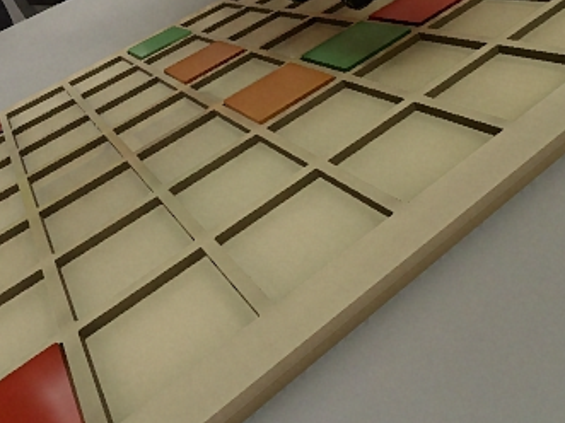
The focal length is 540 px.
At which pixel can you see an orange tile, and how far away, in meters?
(282, 91), 0.151 meters

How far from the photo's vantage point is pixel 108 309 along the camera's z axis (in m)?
0.105

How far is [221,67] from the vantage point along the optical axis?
189 mm

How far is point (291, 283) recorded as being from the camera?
95mm

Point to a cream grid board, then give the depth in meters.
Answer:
(169,333), 0.097 meters

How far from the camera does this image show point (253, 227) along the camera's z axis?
11.2 centimetres

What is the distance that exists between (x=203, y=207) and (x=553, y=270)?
7.5cm

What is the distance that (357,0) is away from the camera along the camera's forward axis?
0.141m

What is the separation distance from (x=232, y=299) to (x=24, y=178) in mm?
106

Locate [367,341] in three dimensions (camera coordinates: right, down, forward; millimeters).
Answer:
(13, 19, 83)

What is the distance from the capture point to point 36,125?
0.221 metres

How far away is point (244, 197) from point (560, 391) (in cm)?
7.4

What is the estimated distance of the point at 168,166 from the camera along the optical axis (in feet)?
0.487

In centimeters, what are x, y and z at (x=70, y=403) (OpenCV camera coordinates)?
(-3.2, 2.9, 8.8)

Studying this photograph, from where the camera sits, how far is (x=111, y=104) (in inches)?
8.04

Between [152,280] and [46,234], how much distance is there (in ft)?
0.157
